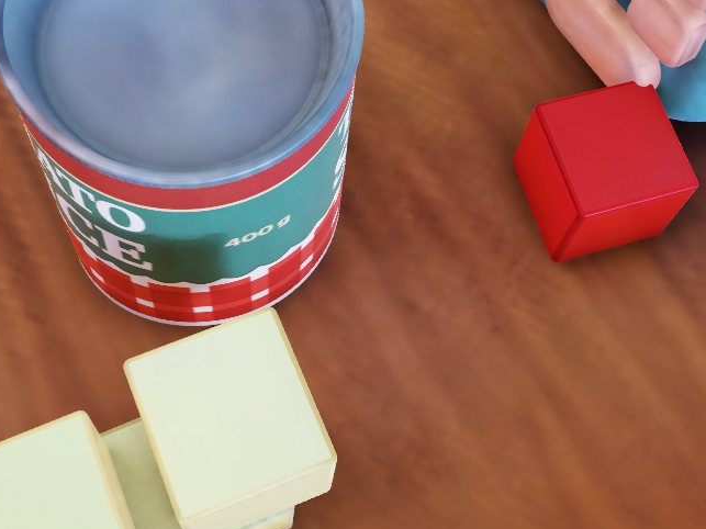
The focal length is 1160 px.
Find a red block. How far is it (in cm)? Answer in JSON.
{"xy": [620, 147], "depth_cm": 26.3}
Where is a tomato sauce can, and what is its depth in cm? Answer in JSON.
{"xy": [113, 42], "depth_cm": 21.9}
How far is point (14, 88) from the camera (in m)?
0.202
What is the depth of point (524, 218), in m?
0.286
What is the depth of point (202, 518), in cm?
19.5
